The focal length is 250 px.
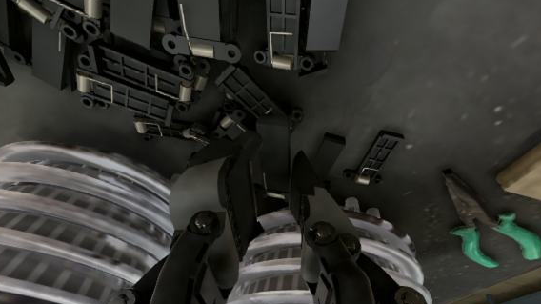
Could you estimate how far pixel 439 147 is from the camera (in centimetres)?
16.8

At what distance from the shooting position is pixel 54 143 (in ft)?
0.540

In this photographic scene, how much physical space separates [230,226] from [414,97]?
129 millimetres

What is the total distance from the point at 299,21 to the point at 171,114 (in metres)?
0.084

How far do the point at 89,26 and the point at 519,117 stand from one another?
0.233m

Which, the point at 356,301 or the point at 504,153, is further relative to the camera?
the point at 504,153

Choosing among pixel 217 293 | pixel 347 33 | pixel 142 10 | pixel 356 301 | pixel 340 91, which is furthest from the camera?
pixel 340 91

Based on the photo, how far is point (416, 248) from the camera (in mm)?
256

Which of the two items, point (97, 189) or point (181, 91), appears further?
point (97, 189)

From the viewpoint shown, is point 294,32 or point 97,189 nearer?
point 294,32

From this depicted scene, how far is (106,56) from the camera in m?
0.133

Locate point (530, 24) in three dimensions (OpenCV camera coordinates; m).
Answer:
(0.122, -0.059, 0.118)

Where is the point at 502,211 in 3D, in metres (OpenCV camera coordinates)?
(0.198, 0.051, 0.203)

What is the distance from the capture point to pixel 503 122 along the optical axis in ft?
0.496

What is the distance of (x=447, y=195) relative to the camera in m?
0.199

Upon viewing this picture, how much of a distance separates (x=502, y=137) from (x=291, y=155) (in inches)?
5.43

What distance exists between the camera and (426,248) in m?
0.254

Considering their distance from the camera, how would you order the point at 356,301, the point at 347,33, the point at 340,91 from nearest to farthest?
the point at 356,301 < the point at 347,33 < the point at 340,91

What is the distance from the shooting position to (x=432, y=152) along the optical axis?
0.565 ft

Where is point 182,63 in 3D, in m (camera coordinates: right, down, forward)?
(-0.043, -0.042, 0.127)

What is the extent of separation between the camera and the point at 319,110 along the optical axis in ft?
0.527

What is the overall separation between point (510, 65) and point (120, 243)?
245 millimetres

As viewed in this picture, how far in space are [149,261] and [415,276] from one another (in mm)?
204
